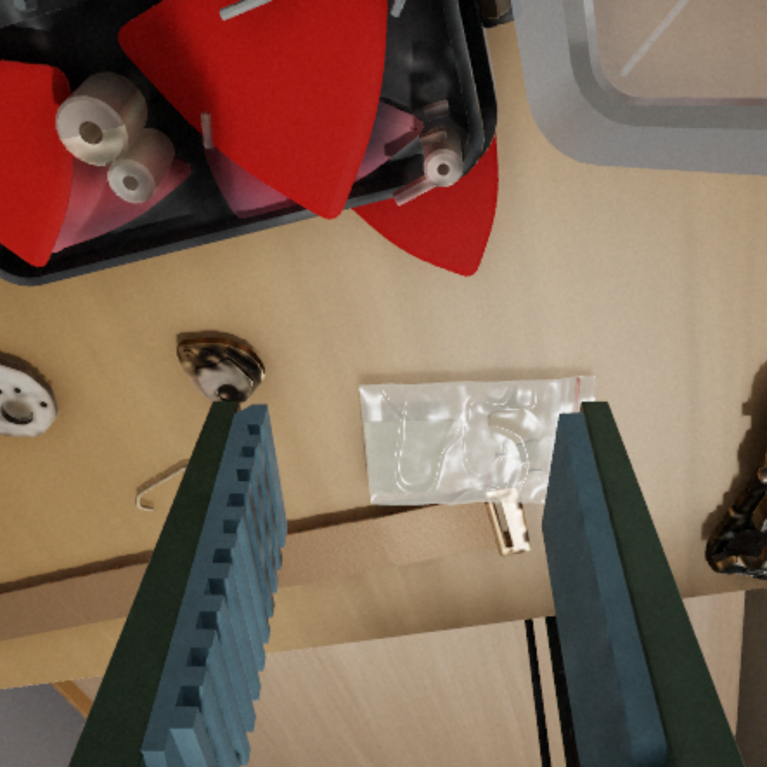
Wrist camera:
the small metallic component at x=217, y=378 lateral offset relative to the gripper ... 4.8 cm left
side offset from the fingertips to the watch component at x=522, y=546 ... 3.2 cm right
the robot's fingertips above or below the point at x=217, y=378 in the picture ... below
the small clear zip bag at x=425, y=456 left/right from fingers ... 0.3 cm right
